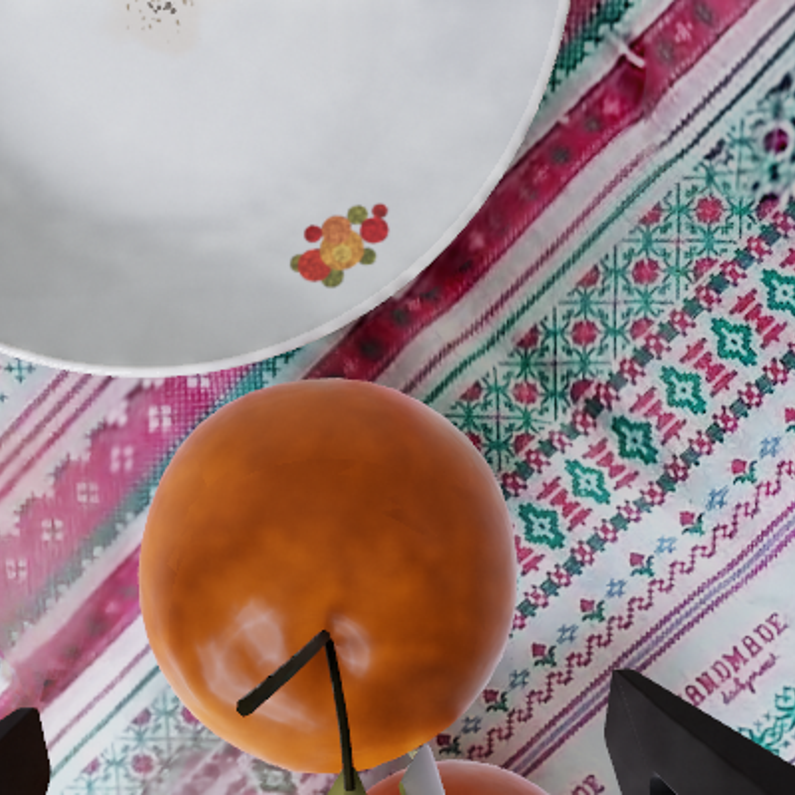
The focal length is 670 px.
<question>lateral delta fingertips to the point at [231, 74]
[cm] No need to be exact. Just the number. Use signs: + is right.</question>
<answer>-2</answer>
<question>Approach-axis distance from fingertips to the orange fruit near [356, 537], please. [cm] No need to be exact. Just the number.</question>
<answer>1</answer>
<question>Does the ray from the fingers go within 1.5 cm of the orange fruit near [356, 537]? Return a boolean.</question>
<answer>false</answer>
<question>Point the gripper at the point at [231, 74]: going by the camera picture, up or down?</question>
<answer>up</answer>
<question>Report fingertip-to-point at [336, 193] range. [cm] No need to be exact. Just the number.</question>
<answer>11</answer>
